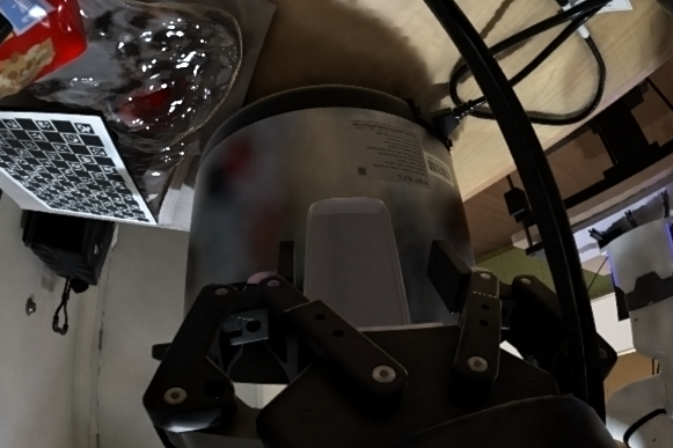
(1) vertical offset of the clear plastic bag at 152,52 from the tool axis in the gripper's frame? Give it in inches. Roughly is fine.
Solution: up: 5 inches
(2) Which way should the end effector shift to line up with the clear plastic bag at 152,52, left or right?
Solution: left
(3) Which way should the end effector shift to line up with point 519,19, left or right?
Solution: right
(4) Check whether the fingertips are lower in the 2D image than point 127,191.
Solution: yes
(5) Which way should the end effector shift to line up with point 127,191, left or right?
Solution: left
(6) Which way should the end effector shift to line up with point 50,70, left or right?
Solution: left
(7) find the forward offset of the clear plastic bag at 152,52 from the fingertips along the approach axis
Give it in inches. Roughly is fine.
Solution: 2 inches
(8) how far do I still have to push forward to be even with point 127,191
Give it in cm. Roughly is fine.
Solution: 18 centimetres
